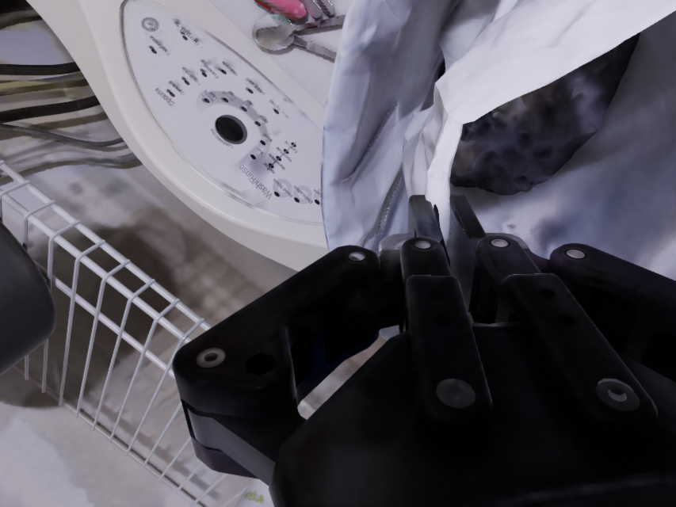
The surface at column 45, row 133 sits 0.763 meters from the camera.
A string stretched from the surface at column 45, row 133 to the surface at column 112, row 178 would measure 0.118 meters.
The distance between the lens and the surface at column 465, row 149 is 0.408 meters.
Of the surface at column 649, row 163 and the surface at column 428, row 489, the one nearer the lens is the surface at column 428, row 489.
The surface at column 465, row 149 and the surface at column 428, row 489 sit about 0.382 meters from each other.
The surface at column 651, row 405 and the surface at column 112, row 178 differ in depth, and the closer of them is the surface at column 651, row 405.
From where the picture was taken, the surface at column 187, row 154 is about 0.495 meters away.
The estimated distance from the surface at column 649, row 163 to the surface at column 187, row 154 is 0.421 meters.
